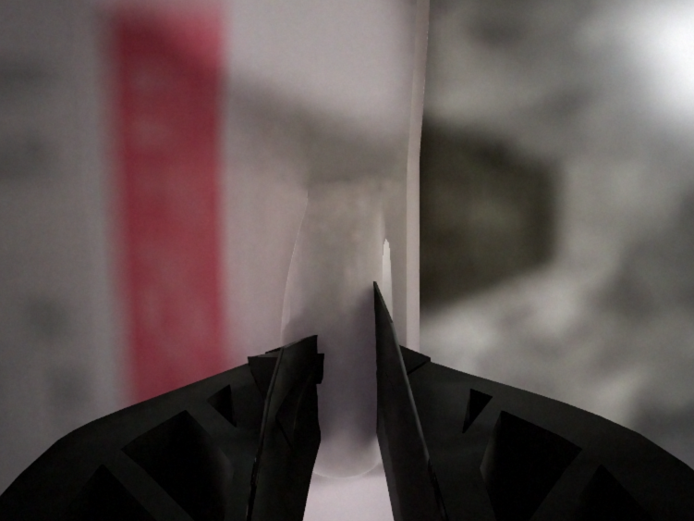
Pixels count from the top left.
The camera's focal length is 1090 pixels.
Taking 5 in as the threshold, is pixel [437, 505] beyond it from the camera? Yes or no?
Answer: no
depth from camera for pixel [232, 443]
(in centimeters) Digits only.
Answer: 8.7
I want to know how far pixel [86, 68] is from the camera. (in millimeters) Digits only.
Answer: 135
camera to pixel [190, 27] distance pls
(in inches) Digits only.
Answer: 5.1
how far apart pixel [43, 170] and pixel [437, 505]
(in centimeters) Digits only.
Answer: 8.2
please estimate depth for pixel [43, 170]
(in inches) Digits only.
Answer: 5.5
